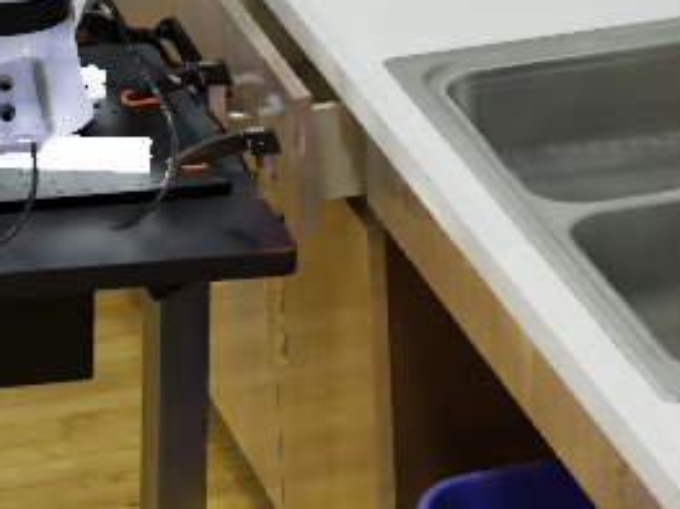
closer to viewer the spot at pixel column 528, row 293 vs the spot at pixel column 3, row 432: The spot at pixel column 528, row 293
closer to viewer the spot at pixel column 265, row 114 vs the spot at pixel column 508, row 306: The spot at pixel column 508, row 306
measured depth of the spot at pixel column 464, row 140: 3.8 meters
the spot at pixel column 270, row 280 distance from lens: 3.9 meters
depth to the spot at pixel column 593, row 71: 4.0 meters
